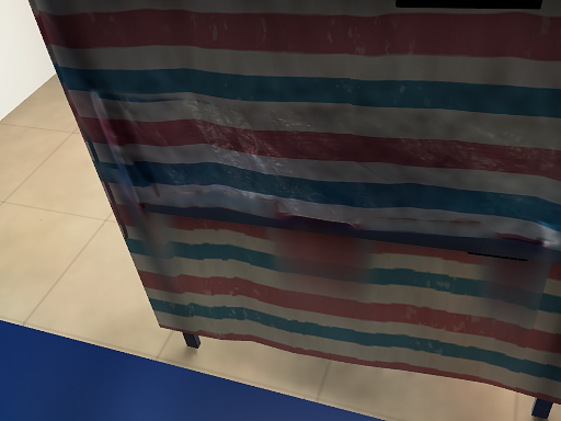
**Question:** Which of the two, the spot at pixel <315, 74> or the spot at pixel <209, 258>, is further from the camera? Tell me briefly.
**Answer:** My answer is the spot at pixel <209, 258>.

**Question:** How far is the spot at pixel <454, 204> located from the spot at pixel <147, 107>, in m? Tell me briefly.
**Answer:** Close to 0.75 meters.

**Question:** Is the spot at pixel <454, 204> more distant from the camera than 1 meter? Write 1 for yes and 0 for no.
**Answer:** 1

